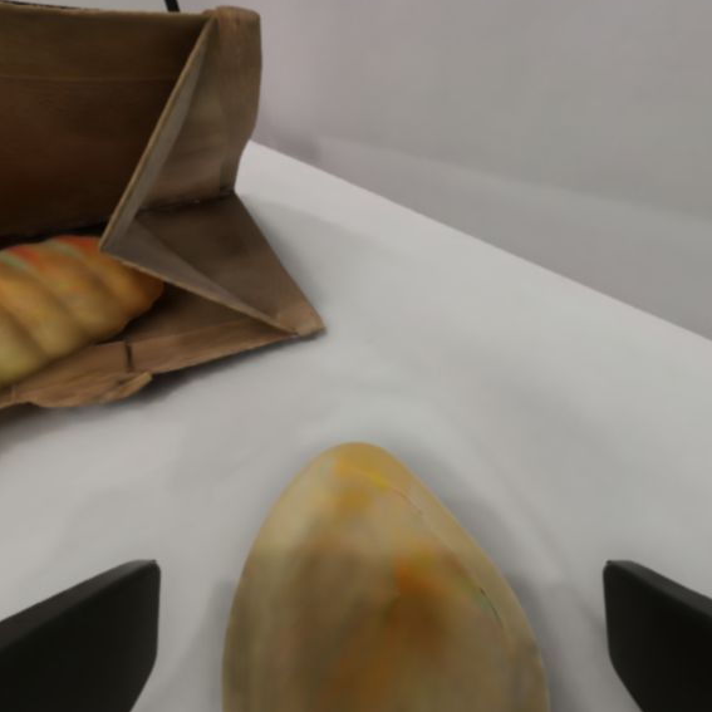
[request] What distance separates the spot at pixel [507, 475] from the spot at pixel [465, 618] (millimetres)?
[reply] 65 mm
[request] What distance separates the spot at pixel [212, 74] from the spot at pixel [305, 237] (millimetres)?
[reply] 140 mm
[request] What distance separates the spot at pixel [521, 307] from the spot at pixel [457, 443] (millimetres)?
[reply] 105 mm
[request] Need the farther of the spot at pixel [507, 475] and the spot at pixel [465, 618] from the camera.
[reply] the spot at pixel [507, 475]
